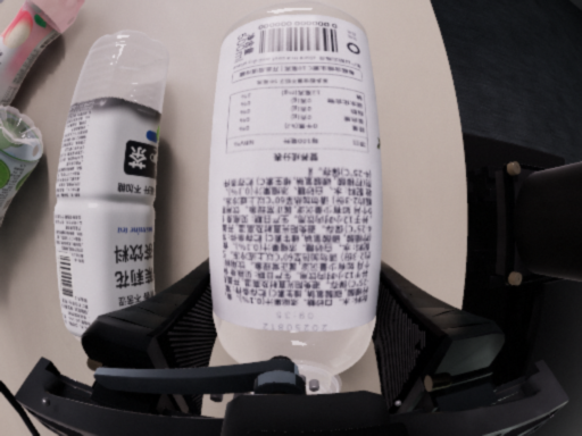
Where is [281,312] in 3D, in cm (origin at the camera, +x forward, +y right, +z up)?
(7.8, -0.3, -2.8)

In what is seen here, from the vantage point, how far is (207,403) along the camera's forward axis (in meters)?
0.16

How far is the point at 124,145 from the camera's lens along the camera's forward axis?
11.4 cm

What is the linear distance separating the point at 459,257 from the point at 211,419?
0.19 m

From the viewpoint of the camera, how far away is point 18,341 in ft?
0.52

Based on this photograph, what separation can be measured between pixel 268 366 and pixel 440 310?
54 mm

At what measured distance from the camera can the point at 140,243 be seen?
125 millimetres

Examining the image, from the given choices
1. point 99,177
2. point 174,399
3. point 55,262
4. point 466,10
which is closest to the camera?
point 174,399

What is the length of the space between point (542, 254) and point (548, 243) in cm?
1.0

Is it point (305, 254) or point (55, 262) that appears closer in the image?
point (305, 254)

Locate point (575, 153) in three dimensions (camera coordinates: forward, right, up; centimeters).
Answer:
(93.6, 170.7, 38.5)

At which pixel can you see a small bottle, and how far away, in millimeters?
(309, 263), 77 millimeters

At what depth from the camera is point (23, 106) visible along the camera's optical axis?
163mm

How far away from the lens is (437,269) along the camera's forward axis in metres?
0.16

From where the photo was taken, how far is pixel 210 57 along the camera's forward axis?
165 millimetres

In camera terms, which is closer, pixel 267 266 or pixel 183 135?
pixel 267 266

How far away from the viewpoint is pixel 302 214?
0.254 ft

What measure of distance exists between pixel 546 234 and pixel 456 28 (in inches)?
56.69
